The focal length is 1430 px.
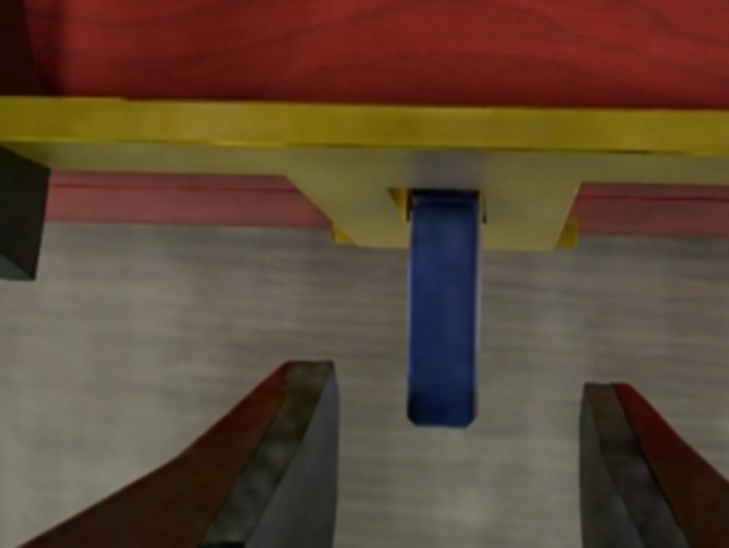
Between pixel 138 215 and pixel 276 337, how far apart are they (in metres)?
0.029

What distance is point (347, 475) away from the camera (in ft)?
0.721

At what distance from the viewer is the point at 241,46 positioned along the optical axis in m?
0.138

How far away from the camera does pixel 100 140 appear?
119mm

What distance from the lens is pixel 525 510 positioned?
8.54 inches

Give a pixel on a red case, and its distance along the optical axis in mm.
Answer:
[541,156], 117 mm

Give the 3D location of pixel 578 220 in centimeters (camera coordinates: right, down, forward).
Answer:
(3.0, -0.7, 20.0)

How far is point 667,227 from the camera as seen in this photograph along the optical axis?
205 millimetres

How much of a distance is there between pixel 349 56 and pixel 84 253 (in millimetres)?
101

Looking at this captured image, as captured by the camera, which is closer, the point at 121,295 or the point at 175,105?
the point at 175,105

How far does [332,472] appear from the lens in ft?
0.479

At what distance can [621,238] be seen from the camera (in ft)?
0.717

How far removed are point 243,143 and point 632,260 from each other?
11.3 centimetres

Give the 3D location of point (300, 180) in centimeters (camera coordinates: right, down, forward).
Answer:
(-0.6, -0.9, 13.7)

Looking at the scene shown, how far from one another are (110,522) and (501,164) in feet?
0.152

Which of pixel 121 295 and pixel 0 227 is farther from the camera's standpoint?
pixel 121 295

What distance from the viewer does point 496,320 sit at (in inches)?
8.64
